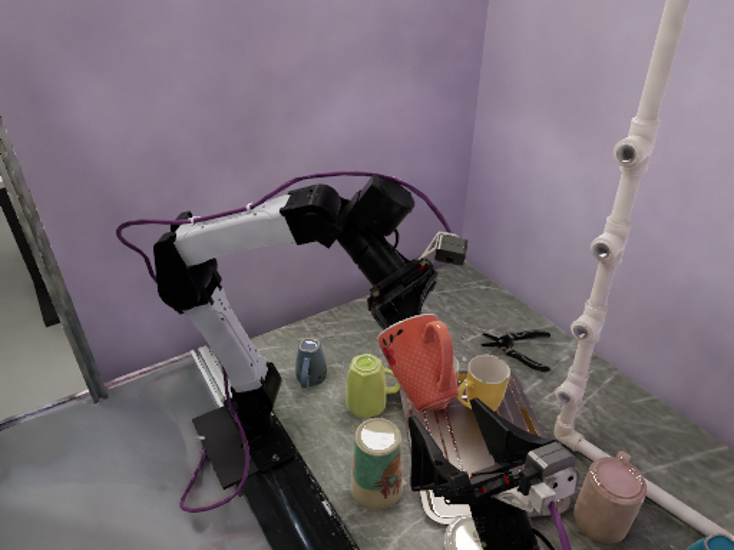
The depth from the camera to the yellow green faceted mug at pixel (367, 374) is 41 inches.
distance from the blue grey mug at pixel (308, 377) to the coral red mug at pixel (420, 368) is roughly 22 inches
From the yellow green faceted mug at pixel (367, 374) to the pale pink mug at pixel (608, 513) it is 18 inches.
